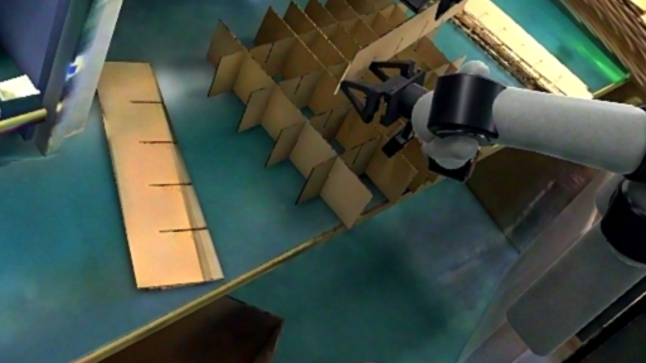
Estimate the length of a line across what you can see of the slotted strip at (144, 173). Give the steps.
Real size: about 9.9 cm
Edge pixels: (115, 181), (174, 166)
Size in pixels = sqrt((174 - 115)^2 + (181 - 166)^2) = 61 px
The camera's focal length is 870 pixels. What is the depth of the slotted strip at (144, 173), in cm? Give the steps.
Distance = focal length * real size / size in pixels = 870 * 9.9 / 61 = 141.2 cm
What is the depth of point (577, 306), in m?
1.24
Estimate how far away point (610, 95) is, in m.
2.46
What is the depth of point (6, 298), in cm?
115.5
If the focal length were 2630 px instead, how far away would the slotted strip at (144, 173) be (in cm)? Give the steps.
Distance = focal length * real size / size in pixels = 2630 * 9.9 / 61 = 426.8 cm
